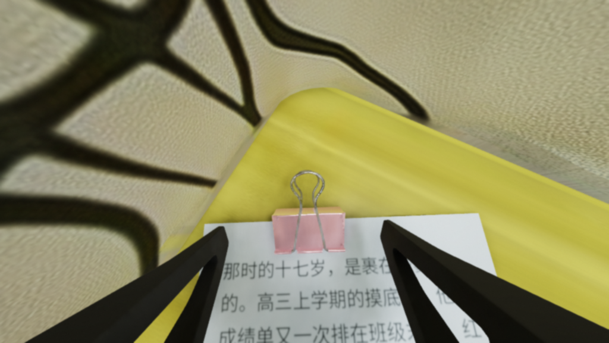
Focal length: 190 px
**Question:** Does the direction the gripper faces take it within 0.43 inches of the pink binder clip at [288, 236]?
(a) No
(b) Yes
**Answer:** (a) No

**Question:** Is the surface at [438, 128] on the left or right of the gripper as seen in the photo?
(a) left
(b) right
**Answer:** (b) right

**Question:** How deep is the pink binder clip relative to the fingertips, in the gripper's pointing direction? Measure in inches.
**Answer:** 0.6 inches

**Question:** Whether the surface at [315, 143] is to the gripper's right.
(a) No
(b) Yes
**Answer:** (b) Yes

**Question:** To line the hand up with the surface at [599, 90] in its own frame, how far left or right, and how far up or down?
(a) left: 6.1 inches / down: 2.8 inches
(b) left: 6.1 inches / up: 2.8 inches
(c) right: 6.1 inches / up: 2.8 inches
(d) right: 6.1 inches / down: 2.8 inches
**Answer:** (c) right: 6.1 inches / up: 2.8 inches

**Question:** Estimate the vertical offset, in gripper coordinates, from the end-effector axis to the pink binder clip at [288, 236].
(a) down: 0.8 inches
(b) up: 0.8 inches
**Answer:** (a) down: 0.8 inches

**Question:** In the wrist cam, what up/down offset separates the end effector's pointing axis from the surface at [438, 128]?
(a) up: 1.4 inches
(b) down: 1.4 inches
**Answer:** (a) up: 1.4 inches

